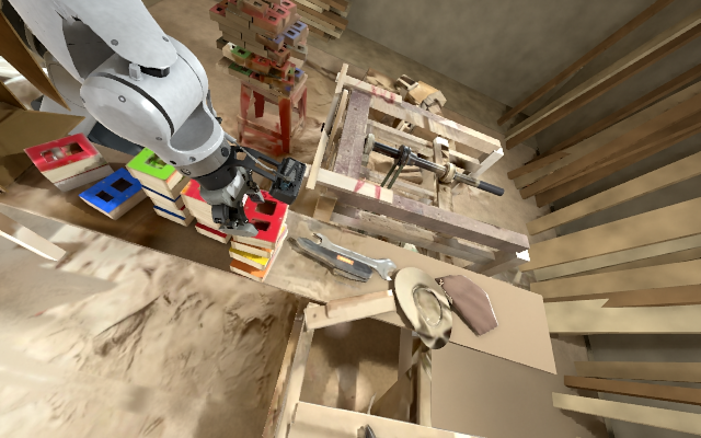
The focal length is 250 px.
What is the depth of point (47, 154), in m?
0.61
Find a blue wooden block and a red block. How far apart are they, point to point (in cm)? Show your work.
Blue wooden block: pixel (113, 193), depth ~ 62.6 cm
Red block: pixel (46, 158), depth ~ 61.6 cm
Difference across the image ~ 17.5 cm
Depth difference = 62.6 - 61.6 = 1.0 cm
Distance = sqrt(difference across the image**2 + depth difference**2) = sqrt(17.5**2 + 1.0**2) = 17.5 cm
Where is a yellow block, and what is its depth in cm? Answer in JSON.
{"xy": [255, 258], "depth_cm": 54.1}
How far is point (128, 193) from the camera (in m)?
0.64
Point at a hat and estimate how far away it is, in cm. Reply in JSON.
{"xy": [424, 318], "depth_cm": 73.0}
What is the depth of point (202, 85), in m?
0.29
